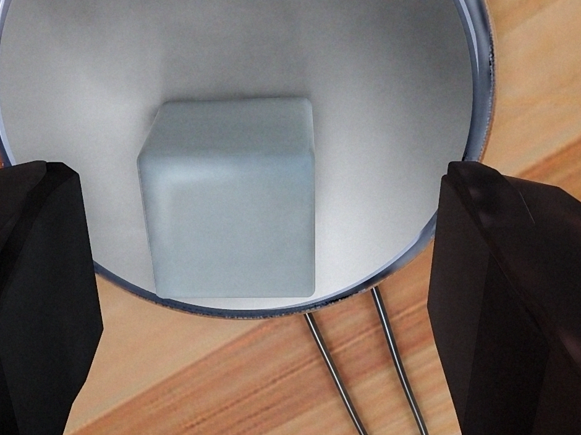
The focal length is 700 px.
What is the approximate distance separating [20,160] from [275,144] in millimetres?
50

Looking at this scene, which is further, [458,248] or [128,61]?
[128,61]

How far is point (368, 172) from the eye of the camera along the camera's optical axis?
0.121m

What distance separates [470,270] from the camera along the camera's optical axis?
0.072 meters

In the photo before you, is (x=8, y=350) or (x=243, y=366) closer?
(x=8, y=350)

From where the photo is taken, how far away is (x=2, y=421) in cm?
6.1

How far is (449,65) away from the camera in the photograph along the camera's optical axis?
112mm

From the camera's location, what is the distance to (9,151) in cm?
11.9

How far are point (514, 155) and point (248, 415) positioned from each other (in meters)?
0.098

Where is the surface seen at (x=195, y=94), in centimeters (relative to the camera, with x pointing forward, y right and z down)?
(11.4, -1.6, -2.0)

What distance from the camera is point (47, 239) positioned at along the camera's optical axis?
0.238ft

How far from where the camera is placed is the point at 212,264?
10.3 centimetres

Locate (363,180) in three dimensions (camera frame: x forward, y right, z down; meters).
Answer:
(0.122, 0.013, -0.006)

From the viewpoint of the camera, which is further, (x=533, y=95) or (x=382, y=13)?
(x=533, y=95)

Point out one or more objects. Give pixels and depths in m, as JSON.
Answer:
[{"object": "light grey cube", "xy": [216, 163], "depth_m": 0.095}]

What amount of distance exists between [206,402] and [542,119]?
111 millimetres

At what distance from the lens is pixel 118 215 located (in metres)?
0.125

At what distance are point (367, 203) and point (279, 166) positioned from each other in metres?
0.033
